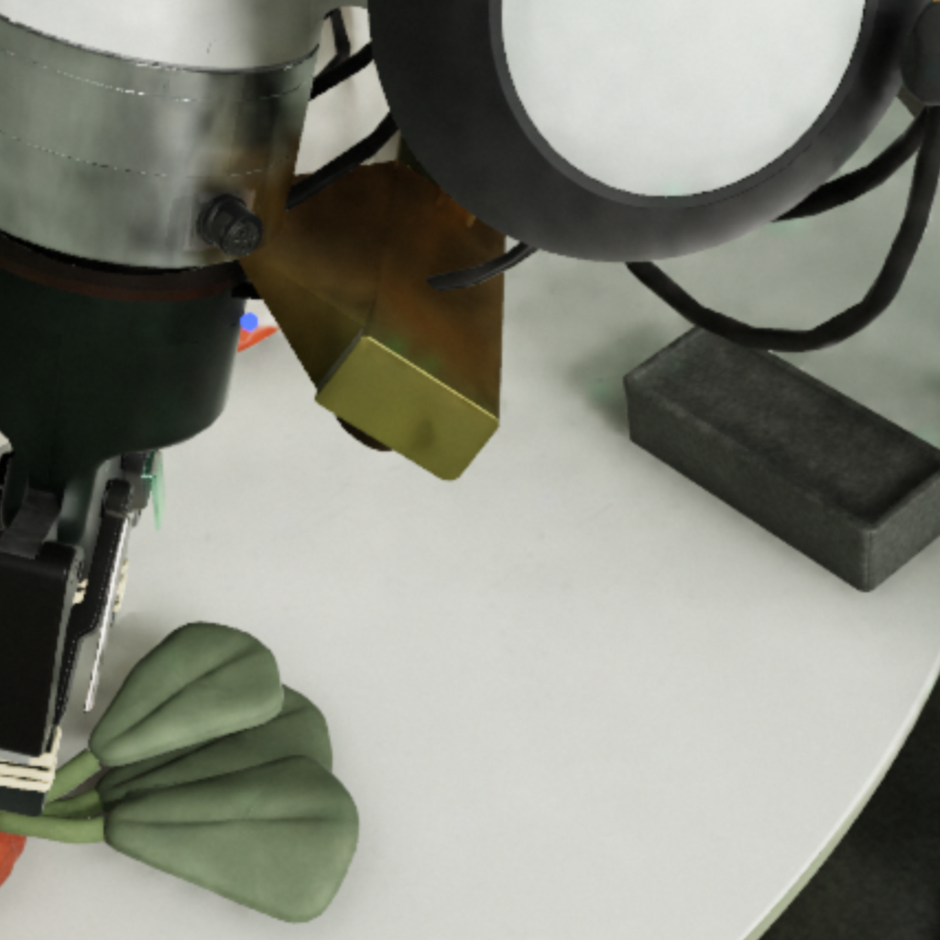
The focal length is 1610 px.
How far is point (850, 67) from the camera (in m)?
0.273
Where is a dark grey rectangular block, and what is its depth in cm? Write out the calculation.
Position in the image: (815, 481)
Endpoints: (649, 358), (932, 541)
Size in pixels = √((932 - 649)² + (541 - 358)²) = 337 px
Physical size ≈ 13.0 cm
Depth = focal length × physical size / size in pixels = 1610 × 13.0 / 337 = 62.1 cm
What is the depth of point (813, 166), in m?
0.289
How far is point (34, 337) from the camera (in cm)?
38.0
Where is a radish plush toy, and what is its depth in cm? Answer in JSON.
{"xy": [214, 809], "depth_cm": 52.1}
